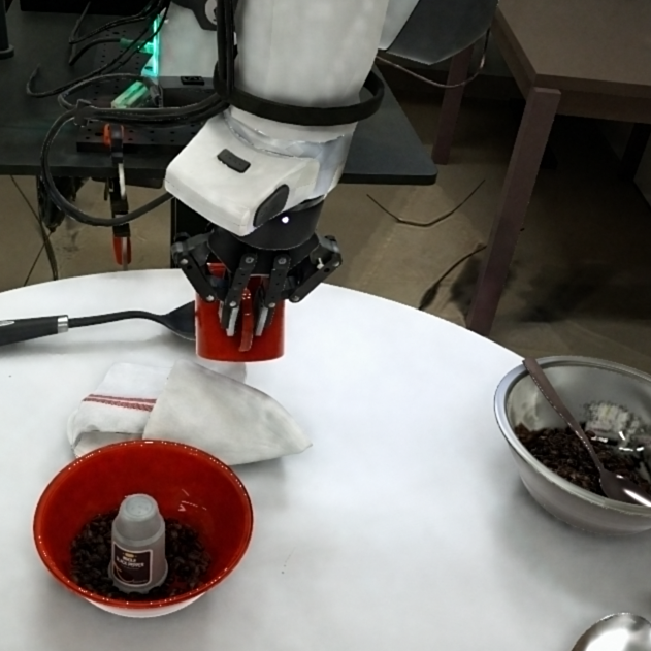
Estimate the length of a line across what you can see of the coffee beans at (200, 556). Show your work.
True span: about 2.6 cm
Endpoints: (185, 546), (211, 563)
Span in pixels = sqrt((211 - 185)^2 + (563 - 546)^2) = 31 px
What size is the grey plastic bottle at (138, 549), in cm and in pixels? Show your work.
True span: about 7.5 cm
Endpoints: (138, 494), (138, 591)
Span in pixels = 591 - 494 = 97 px
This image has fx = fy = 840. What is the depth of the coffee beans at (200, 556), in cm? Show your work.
Depth = focal length * true span / span in pixels = 840 * 2.6 / 31 = 70.5 cm
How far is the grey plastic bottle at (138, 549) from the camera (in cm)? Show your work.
Depth = focal length * true span / span in pixels = 840 * 7.5 / 97 = 64.9 cm
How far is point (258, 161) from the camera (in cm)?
51.7
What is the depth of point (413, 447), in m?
0.794
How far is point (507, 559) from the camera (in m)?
0.692
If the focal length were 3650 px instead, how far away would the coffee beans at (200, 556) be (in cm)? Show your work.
Depth = focal length * true span / span in pixels = 3650 * 2.6 / 31 = 306.1 cm
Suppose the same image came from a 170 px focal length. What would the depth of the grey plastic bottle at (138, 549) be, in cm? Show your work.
Depth = focal length * true span / span in pixels = 170 * 7.5 / 97 = 13.1 cm
